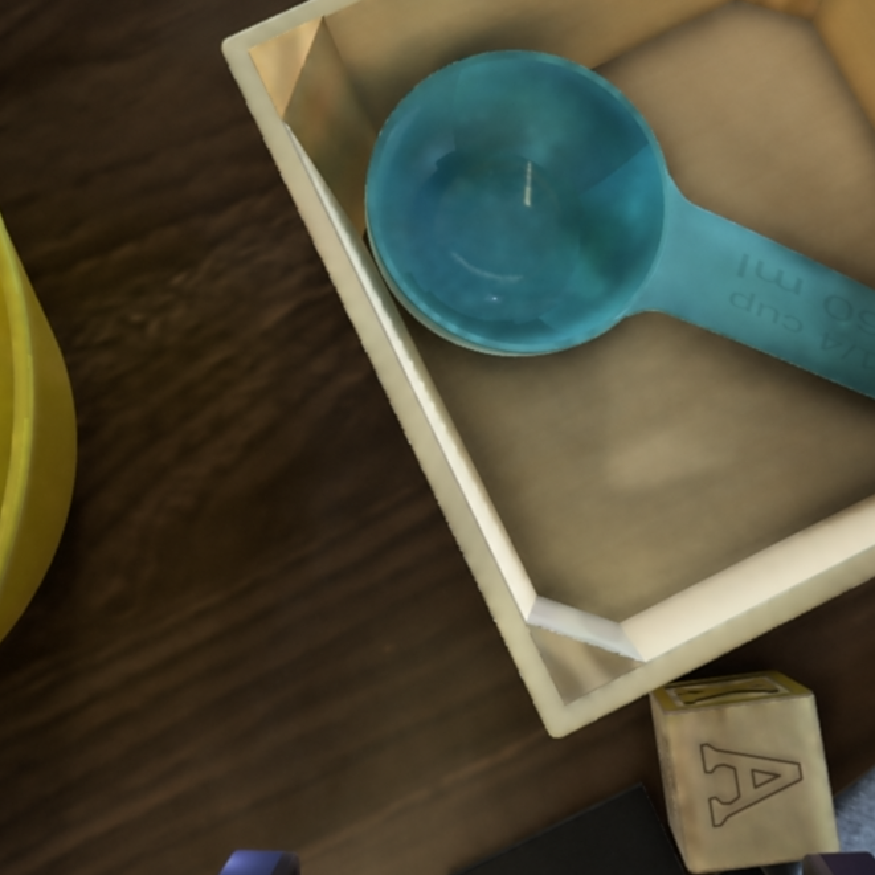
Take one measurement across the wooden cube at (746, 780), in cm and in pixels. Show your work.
Physical size: about 3.9 cm
Endpoints: (730, 676), (759, 865)
Size in pixels = sqrt((759 - 730)^2 + (865 - 676)^2) = 191 px
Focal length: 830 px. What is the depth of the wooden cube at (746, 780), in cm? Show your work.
Depth = focal length * physical size / size in pixels = 830 * 3.9 / 191 = 16.9 cm
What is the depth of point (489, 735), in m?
0.189
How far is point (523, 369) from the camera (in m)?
0.195
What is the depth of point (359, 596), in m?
0.194
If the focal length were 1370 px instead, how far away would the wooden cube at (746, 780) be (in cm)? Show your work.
Depth = focal length * physical size / size in pixels = 1370 * 3.9 / 191 = 28.0 cm
